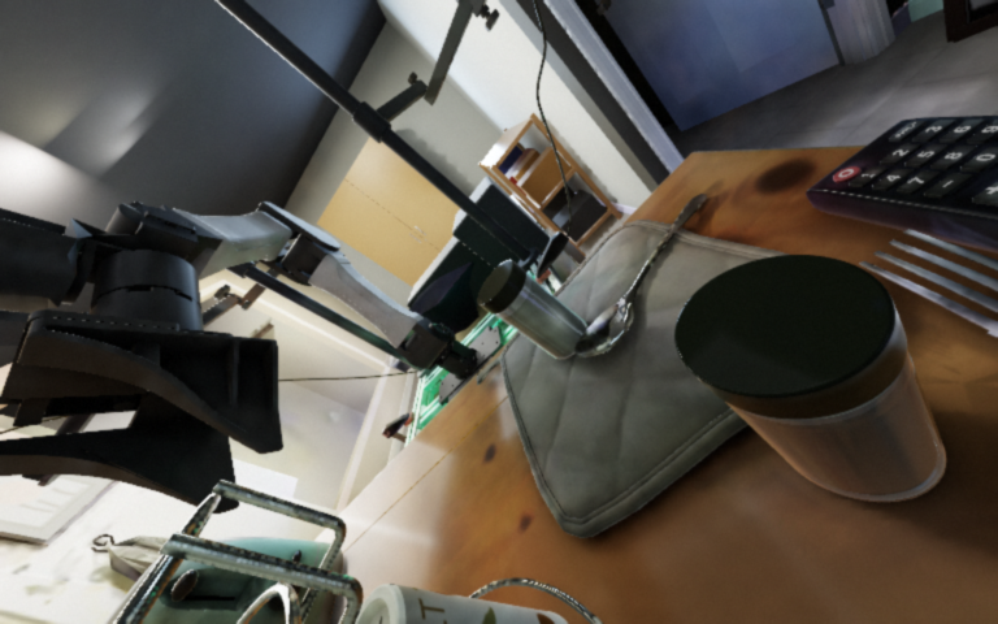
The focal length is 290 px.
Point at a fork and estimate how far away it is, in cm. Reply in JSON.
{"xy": [915, 287], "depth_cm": 11.4}
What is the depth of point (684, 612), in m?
0.12
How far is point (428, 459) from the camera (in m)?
0.36
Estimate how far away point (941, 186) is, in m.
0.11
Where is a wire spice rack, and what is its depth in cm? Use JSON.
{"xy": [138, 611], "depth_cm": 3.9}
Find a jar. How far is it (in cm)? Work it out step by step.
Location: (556, 330)
Edge pixels: (530, 340), (560, 301)
Apparent size = √((560 - 530)² + (340 - 301)²) = 49 px
Real size ≈ 4.0 cm
Distance = focal length × real size / apparent size = 290 × 4.0 / 49 = 23.7 cm
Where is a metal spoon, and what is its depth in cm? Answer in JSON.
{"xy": [586, 347], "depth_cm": 22.5}
